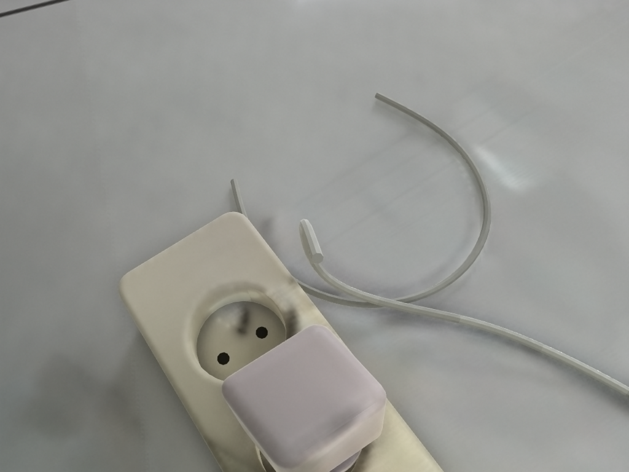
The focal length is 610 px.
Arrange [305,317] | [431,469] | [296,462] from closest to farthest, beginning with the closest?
[296,462] → [431,469] → [305,317]

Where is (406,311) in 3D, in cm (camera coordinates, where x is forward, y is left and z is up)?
(25.8, -3.9, -3.2)

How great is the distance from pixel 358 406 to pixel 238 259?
9.7 cm

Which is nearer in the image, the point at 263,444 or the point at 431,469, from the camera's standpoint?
the point at 263,444

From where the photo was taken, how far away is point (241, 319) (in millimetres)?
247

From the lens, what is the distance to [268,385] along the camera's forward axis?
168mm

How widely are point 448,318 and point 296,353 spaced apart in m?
0.105

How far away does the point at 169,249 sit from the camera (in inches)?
9.76

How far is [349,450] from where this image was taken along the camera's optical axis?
7.33 inches

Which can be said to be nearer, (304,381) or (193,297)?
(304,381)

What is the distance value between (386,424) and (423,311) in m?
0.063

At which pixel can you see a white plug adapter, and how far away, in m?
(304,414), 0.164 m

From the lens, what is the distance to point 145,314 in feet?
0.768

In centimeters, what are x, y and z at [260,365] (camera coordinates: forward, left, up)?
(17.1, 1.5, -3.6)

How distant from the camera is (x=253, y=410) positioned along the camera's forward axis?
16.5 centimetres

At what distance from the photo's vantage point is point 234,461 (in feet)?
0.673

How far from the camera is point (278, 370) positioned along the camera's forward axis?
170 mm

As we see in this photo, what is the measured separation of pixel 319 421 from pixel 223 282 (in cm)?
9.1
